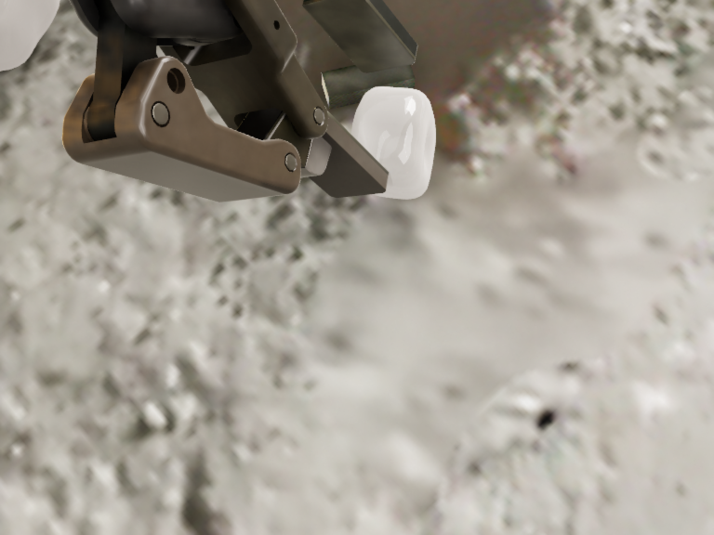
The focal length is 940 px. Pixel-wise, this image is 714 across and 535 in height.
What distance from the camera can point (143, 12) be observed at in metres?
0.213

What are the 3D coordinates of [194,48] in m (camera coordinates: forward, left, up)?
(0.258, 0.044, 0.060)

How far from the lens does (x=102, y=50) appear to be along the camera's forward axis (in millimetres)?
217

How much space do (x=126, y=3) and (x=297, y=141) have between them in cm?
6.7

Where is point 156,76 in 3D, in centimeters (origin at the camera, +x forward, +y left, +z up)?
(21.0, 4.5, 4.3)

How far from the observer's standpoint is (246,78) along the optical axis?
0.251 meters

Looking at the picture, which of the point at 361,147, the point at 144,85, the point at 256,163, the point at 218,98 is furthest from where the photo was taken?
the point at 361,147

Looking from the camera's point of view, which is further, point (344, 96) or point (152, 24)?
point (344, 96)

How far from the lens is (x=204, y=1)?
0.747 feet

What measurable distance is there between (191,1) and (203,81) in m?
0.035

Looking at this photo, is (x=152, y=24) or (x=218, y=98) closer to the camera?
(x=152, y=24)

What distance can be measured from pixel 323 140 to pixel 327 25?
53mm

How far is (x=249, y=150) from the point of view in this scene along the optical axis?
0.236 meters

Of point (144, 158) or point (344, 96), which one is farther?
point (344, 96)

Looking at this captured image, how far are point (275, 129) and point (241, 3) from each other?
0.120 ft

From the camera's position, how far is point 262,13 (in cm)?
23.6

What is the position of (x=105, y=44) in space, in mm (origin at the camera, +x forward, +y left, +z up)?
(217, 58, 51)

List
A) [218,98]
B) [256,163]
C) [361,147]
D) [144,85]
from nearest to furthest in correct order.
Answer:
[144,85] → [256,163] → [218,98] → [361,147]

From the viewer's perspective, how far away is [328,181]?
297 mm

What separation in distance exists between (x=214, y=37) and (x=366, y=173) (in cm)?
6.9

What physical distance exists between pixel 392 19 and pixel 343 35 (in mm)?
17

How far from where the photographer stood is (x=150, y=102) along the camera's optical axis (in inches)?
8.18

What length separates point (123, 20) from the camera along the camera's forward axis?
215 millimetres
